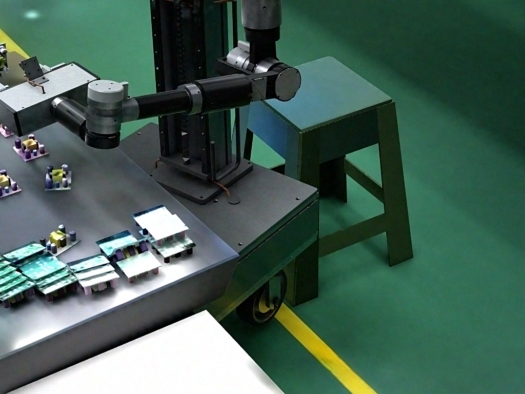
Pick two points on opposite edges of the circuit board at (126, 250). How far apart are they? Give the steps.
Real size ~ 5.4 cm
Opposite edges: (112, 258), (145, 242)
Size in pixels = sqrt((145 - 112)**2 + (258 - 242)**2) = 37 px
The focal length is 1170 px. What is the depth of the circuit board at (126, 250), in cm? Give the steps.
Depth = focal length * real size / size in pixels = 1170 * 5.4 / 37 = 170.8 cm
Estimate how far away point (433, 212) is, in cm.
319.5
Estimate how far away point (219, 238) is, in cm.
173.1
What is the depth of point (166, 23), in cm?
246.7
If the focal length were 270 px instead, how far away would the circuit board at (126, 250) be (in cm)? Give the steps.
Depth = focal length * real size / size in pixels = 270 * 5.4 / 37 = 39.4 cm
